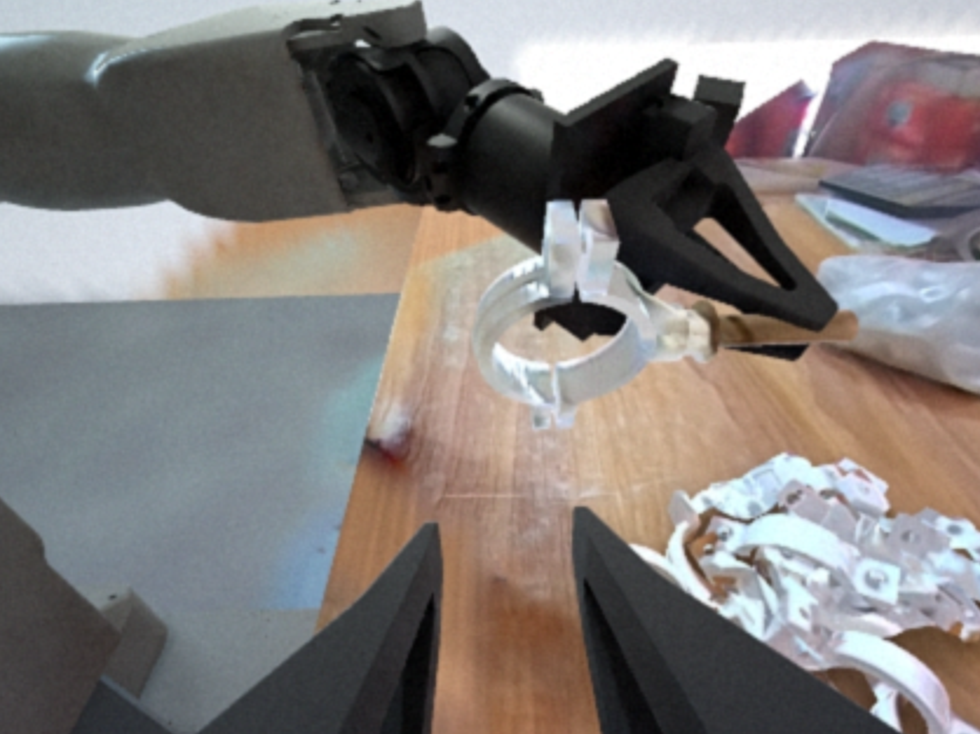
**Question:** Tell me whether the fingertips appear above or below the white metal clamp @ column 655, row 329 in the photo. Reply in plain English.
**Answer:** In the photo, the fingertips are below the white metal clamp @ column 655, row 329.

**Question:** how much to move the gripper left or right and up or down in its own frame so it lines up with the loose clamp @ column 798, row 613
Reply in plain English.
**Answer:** The sideways and vertical offset from the gripper's axis to the loose clamp @ column 798, row 613 is 129 millimetres right and 105 millimetres down.

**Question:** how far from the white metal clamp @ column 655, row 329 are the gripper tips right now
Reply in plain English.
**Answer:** The straight-line distance between the gripper tips and the white metal clamp @ column 655, row 329 is 89 millimetres.

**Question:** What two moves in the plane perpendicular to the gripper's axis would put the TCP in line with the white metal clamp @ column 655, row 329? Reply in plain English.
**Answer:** Aligning the claw with the white metal clamp @ column 655, row 329 in the gripper's own frame takes 51 millimetres right and 24 millimetres up.

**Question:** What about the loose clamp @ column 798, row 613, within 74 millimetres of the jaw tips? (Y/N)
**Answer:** N

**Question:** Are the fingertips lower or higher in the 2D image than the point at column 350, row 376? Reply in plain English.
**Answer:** In the 2D image, the fingertips appear lower than the point at column 350, row 376.

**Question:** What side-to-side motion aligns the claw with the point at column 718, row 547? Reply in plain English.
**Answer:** Measured left/right from the fingertips, the point at column 718, row 547 sits 119 millimetres right.

